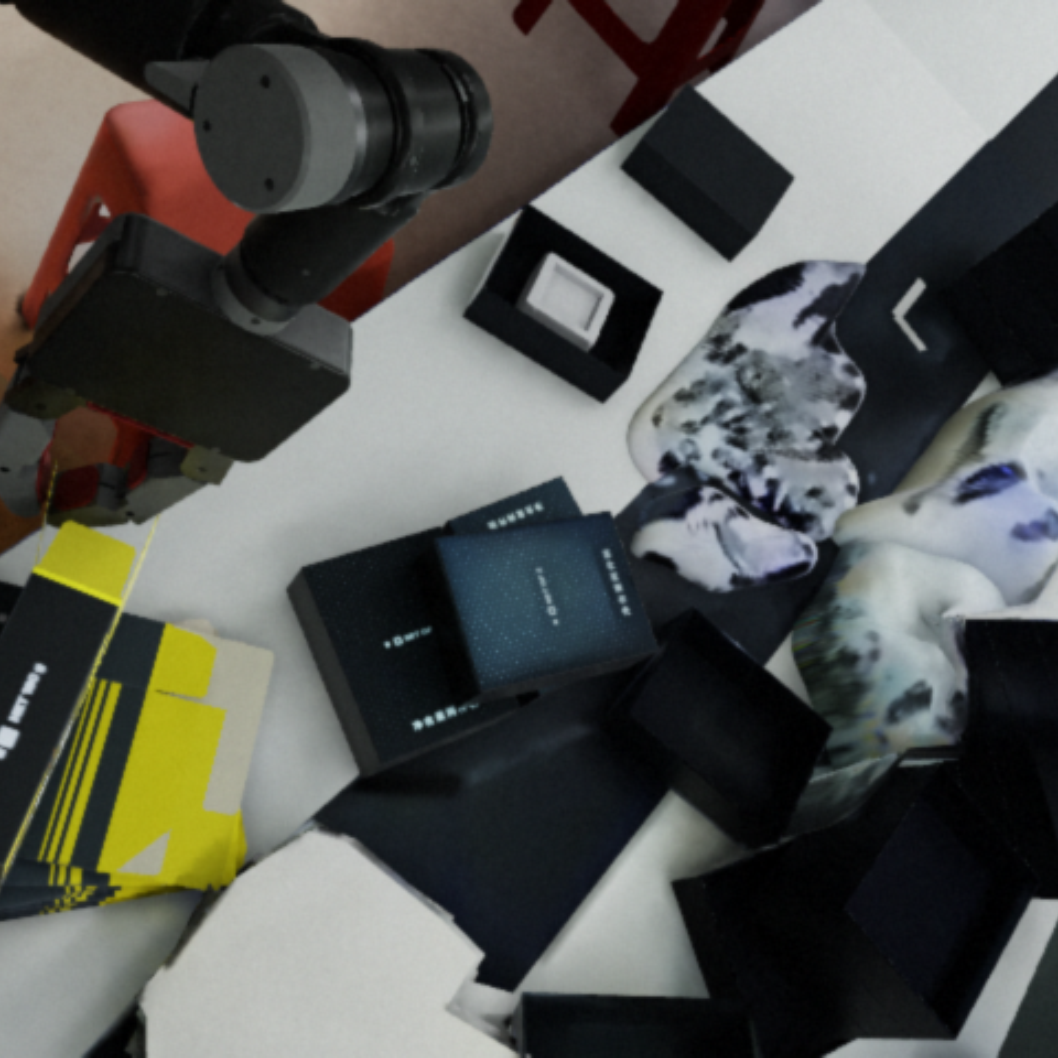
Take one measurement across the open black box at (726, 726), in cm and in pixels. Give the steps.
True size ≈ 14.4 cm
Edge pixels: (673, 791), (771, 674)
Apparent size = √((771 - 673)² + (791 - 674)²) = 153 px
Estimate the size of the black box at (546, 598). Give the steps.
True size ≈ 17.6 cm
Edge pixels: (432, 627), (633, 577)
Apparent size = √((633 - 432)² + (627 - 577)²) = 207 px
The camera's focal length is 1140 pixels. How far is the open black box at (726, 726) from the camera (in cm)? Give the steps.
Depth = focal length × true size / apparent size = 1140 × 14.4 / 153 = 107.3 cm
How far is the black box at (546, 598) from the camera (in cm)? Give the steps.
Depth = focal length × true size / apparent size = 1140 × 17.6 / 207 = 96.9 cm
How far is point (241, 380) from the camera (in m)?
0.632
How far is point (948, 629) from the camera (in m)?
1.099
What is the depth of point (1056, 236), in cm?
133.4
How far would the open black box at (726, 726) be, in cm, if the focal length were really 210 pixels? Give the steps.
Depth = focal length × true size / apparent size = 210 × 14.4 / 153 = 19.8 cm
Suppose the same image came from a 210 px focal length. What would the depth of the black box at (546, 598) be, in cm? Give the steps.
Depth = focal length × true size / apparent size = 210 × 17.6 / 207 = 17.9 cm
